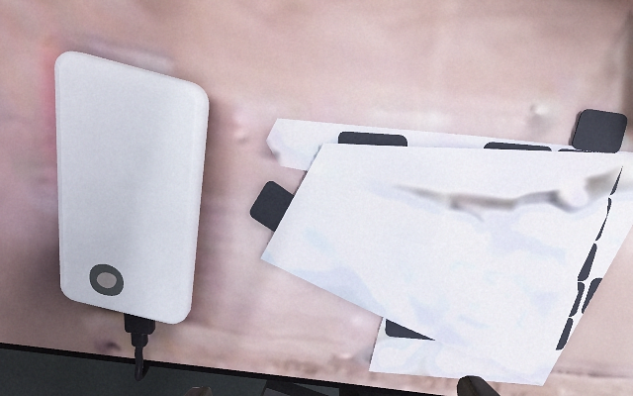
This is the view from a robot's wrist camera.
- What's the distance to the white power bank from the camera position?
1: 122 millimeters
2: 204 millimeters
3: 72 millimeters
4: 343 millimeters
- 2: 204 millimeters
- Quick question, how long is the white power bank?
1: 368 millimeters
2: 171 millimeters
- 2: 171 millimeters
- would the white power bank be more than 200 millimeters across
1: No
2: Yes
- 1: No
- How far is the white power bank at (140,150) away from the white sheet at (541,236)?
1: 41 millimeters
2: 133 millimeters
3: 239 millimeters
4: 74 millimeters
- 3: 239 millimeters
